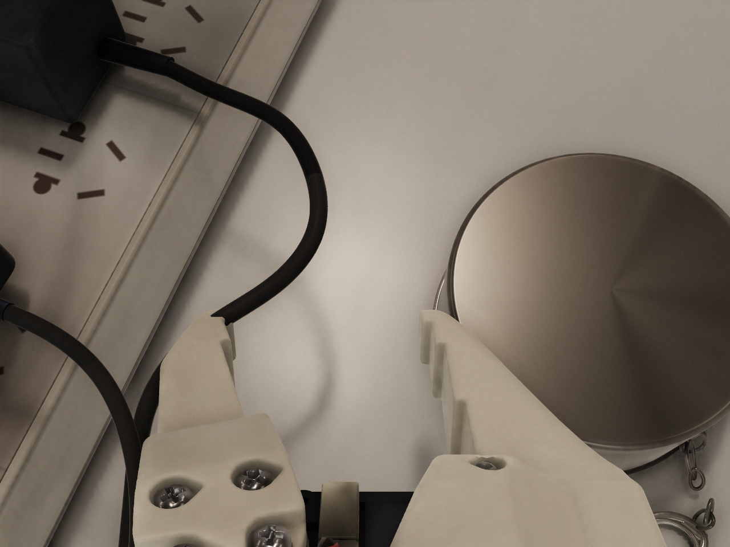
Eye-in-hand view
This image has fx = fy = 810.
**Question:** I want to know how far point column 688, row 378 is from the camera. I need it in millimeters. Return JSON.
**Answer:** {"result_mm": 185}

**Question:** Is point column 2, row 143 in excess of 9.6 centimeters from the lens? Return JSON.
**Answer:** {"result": true}

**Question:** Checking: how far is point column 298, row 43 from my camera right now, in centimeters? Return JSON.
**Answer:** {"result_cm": 25.9}

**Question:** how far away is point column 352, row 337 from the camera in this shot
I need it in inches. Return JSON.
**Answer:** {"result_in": 8.8}

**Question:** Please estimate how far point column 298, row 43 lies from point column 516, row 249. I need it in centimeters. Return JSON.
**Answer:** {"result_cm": 10.8}

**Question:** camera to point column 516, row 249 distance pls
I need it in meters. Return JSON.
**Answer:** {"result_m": 0.198}

